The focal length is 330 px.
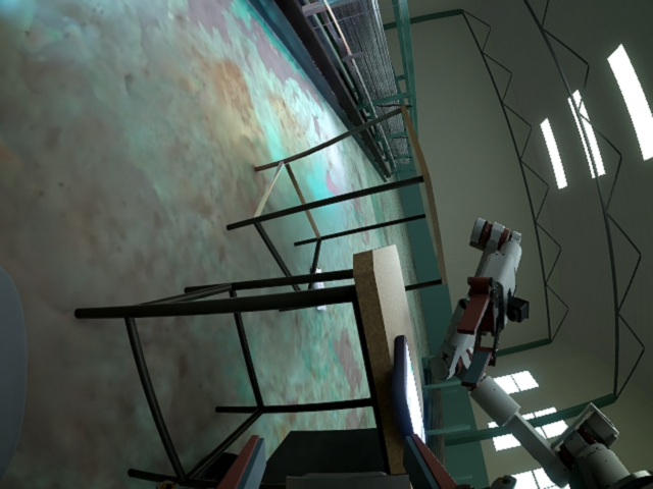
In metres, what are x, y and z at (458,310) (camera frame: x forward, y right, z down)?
(0.640, 0.273, 0.136)

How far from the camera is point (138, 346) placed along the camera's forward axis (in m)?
0.357

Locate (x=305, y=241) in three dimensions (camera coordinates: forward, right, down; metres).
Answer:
(1.273, -0.080, -0.010)

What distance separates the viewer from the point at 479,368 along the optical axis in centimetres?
36.8

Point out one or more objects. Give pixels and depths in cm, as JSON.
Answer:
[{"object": "smartphone", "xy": [401, 392], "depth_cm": 22.6}, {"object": "low stool", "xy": [384, 292], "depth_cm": 29.1}, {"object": "metal rack", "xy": [293, 19], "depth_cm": 156.2}]

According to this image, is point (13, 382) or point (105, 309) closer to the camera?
point (13, 382)

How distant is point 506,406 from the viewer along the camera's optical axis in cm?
59.7

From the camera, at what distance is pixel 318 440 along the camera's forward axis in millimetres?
475

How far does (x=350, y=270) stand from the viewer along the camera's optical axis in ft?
1.714

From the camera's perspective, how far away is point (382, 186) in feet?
2.408

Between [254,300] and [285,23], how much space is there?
68.94 inches

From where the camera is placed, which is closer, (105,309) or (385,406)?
(385,406)

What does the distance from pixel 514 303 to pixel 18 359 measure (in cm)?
58.6

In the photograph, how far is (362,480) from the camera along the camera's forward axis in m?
0.059

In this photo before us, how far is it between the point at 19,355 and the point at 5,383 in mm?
38

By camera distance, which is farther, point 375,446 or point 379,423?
point 375,446

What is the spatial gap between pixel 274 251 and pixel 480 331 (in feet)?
1.950

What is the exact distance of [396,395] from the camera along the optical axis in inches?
8.93
